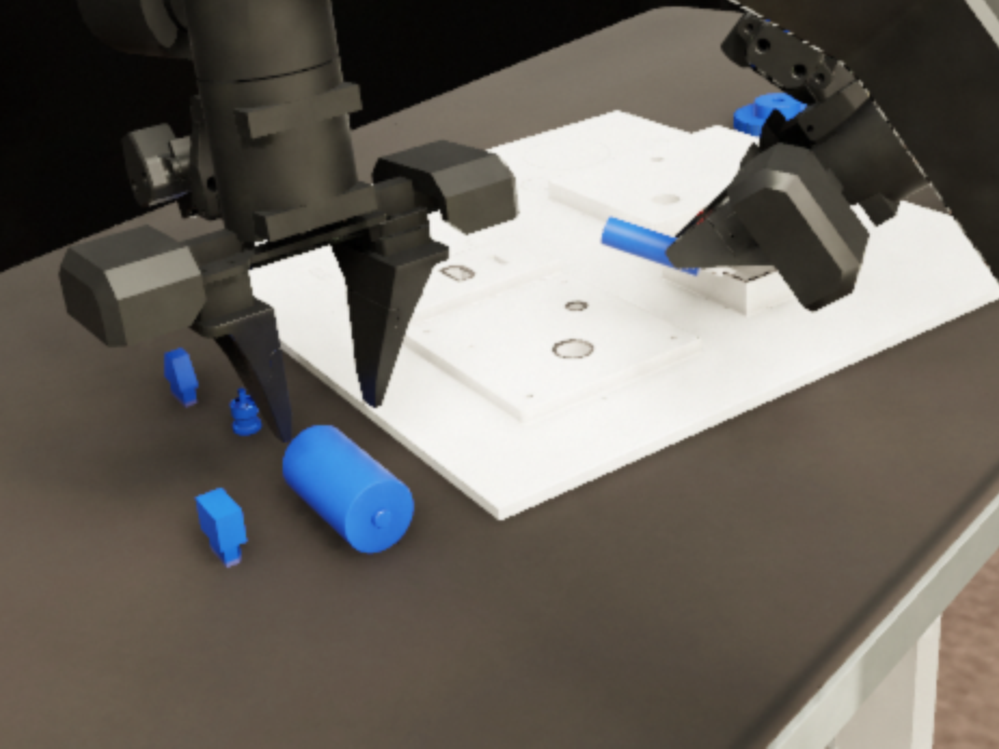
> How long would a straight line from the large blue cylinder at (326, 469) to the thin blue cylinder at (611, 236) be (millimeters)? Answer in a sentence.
In the real scene, the large blue cylinder at (326, 469) and the thin blue cylinder at (611, 236) are separated by 194 millimetres, point to point.
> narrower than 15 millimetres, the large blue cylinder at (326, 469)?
No
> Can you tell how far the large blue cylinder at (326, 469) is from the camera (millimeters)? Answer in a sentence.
The large blue cylinder at (326, 469) is at a depth of 570 millimetres.
